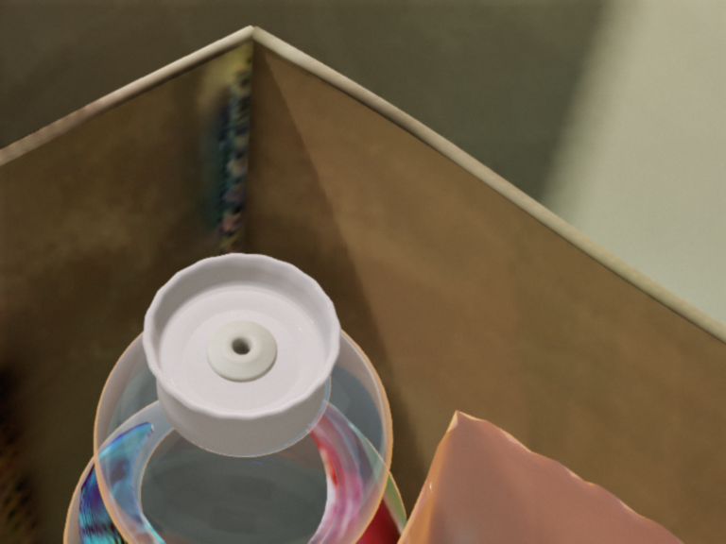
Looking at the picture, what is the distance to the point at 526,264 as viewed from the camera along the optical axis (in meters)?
0.496

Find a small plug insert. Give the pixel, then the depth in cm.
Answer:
(246,345), 48.2 cm

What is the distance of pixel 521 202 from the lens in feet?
1.582

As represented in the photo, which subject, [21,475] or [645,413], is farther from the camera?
[21,475]

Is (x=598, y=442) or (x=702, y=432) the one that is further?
(x=598, y=442)

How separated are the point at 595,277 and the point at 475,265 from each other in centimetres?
4.2

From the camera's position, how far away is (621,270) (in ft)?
1.546

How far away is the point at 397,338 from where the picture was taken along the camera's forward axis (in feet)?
1.851

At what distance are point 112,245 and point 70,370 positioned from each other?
4.4 cm

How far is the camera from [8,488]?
569 mm

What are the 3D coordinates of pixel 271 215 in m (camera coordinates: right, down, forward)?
(-0.026, -0.016, 0.569)

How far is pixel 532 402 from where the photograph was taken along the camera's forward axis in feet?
1.745

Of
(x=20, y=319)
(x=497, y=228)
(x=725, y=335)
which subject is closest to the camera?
(x=725, y=335)

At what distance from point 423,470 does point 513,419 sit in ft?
0.211

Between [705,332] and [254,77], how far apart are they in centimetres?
14.0

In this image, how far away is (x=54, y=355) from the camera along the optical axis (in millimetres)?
552

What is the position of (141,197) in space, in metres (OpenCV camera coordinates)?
(-0.059, -0.020, 0.534)

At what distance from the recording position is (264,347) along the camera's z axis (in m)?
0.479
